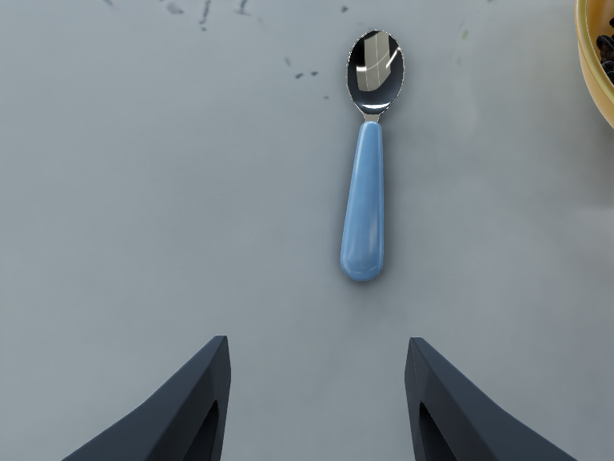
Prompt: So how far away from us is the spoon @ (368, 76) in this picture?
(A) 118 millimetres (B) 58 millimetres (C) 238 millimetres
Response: (C) 238 millimetres

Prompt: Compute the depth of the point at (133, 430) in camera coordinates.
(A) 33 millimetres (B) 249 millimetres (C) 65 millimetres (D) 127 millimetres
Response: (C) 65 millimetres

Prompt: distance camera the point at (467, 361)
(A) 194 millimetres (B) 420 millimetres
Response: (A) 194 millimetres

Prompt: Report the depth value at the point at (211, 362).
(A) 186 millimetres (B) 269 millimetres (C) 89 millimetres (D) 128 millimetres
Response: (C) 89 millimetres

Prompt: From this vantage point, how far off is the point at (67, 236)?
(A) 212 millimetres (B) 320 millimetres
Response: (A) 212 millimetres

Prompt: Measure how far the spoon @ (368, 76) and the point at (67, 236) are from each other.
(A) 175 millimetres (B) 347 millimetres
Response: (A) 175 millimetres

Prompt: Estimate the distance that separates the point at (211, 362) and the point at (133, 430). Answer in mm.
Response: 25 millimetres.

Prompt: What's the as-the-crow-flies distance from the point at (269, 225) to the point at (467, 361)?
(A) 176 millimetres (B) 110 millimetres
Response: (B) 110 millimetres

